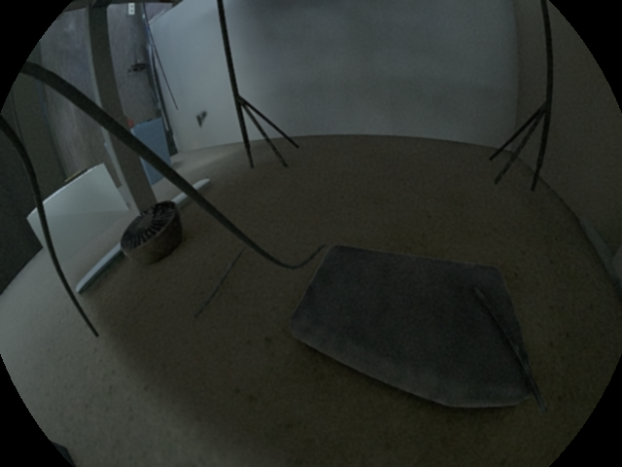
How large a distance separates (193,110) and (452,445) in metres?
2.212

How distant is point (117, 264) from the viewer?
52.0 cm

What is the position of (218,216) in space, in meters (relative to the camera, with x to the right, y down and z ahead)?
(-0.058, -0.011, 0.134)

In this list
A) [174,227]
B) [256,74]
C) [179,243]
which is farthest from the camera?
[256,74]

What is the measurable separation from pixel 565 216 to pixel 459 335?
694mm

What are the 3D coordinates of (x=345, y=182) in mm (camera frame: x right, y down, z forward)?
(111, -164, 719)

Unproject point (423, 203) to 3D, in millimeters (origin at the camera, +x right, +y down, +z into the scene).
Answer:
(299, -79, 560)

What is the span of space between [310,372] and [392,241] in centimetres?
30.4

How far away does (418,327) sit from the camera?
24.1 centimetres

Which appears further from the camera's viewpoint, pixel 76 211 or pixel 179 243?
pixel 76 211

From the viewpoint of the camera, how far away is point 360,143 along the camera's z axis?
1.098m

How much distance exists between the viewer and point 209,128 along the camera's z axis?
5.317ft

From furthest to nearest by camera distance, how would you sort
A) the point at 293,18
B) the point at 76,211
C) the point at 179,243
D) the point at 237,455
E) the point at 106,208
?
1. the point at 293,18
2. the point at 106,208
3. the point at 76,211
4. the point at 179,243
5. the point at 237,455

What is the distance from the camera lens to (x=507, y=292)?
245 millimetres

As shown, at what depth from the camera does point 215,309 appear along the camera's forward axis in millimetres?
368

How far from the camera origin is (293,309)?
1.163ft

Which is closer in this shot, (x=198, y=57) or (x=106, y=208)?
(x=106, y=208)

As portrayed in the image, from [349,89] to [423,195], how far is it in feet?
2.933

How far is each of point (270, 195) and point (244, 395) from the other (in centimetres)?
58.0

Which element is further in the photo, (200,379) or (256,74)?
(256,74)

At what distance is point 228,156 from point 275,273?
1090 millimetres

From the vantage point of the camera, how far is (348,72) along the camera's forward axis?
41.92 inches

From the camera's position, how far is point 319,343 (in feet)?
0.855
